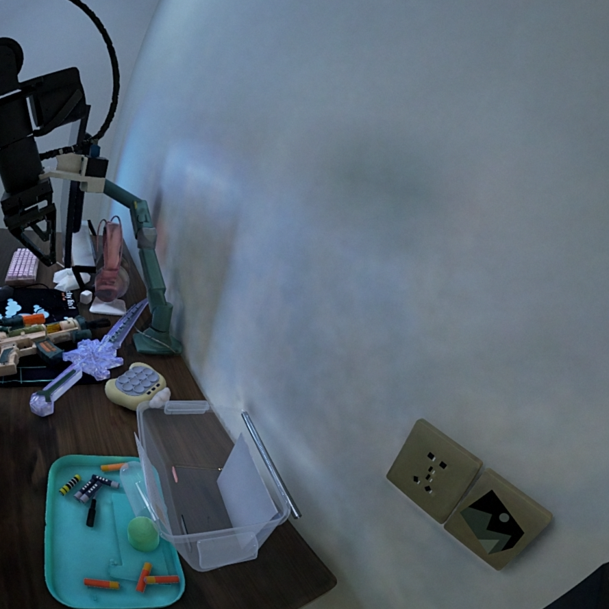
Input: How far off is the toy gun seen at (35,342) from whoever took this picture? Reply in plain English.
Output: It's 0.573 meters away.
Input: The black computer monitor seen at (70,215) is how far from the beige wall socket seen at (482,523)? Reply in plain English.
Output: The distance is about 0.862 meters.
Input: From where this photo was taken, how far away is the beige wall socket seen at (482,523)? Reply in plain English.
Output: Roughly 0.261 meters.
